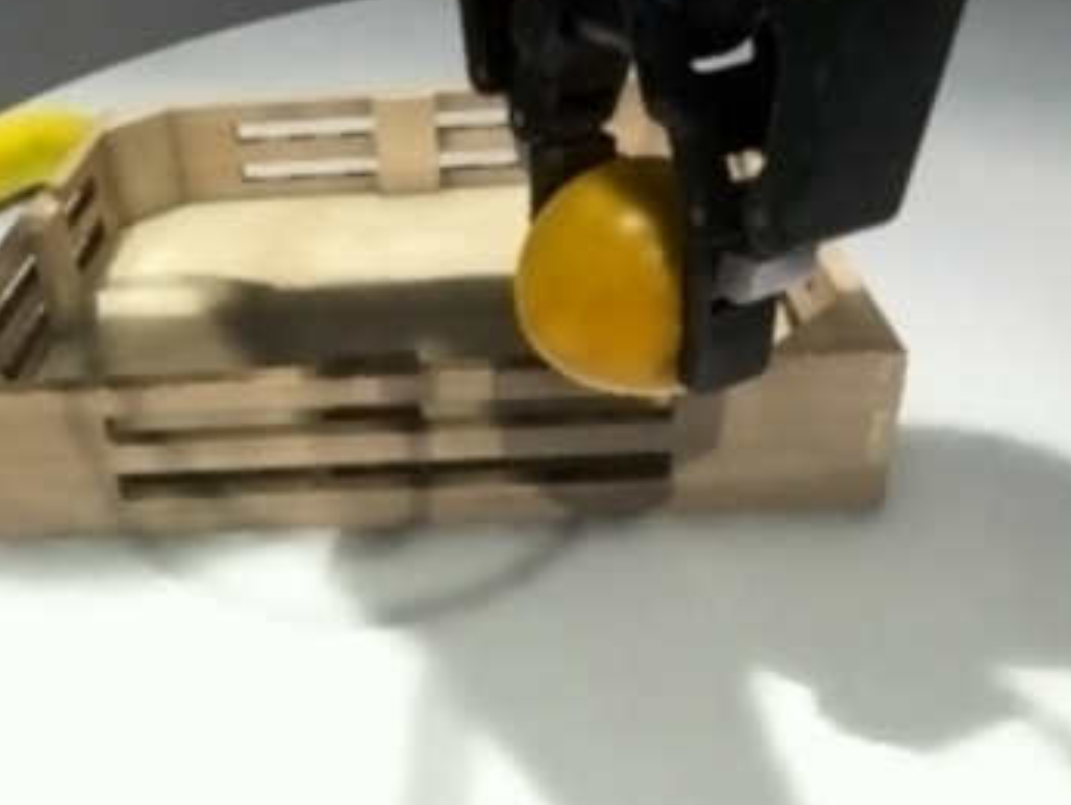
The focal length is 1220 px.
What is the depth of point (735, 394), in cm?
34.7
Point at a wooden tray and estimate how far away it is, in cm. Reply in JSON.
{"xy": [357, 314], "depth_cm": 49.4}
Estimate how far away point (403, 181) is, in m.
0.595
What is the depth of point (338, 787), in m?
0.293
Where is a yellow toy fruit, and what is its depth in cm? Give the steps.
Location: (592, 227)
Edge pixels: (595, 386), (609, 161)
Apparent size = sqrt((609 - 595)^2 + (386 - 161)^2) = 225 px
True size ≈ 5.2 cm
Distance = focal length * true size / apparent size = 1220 * 5.2 / 225 = 28.2 cm
